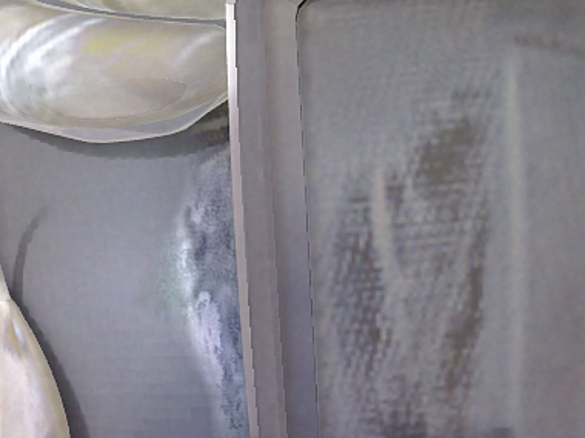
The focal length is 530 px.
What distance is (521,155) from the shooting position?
0.504 ft

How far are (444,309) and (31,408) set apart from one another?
22.0cm

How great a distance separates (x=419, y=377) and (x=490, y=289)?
35mm

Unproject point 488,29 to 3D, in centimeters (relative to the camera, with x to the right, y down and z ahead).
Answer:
(6.3, -6.0, 15.3)

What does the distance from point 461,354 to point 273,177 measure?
0.265 ft

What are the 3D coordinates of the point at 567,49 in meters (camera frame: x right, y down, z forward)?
(0.090, -0.055, 0.150)

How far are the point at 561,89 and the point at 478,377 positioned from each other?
96 millimetres

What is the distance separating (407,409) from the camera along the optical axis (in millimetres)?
160

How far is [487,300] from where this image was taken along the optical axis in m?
0.156

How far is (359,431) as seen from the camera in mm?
161

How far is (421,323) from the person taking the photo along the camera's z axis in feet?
0.520

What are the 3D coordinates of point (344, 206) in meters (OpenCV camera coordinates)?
(0.016, -0.004, 0.160)

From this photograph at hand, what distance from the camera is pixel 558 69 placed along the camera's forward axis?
151 millimetres

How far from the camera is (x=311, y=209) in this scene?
6.33 inches

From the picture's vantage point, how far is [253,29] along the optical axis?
157 mm

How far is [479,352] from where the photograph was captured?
15.7 cm

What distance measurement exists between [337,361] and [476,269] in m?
0.052
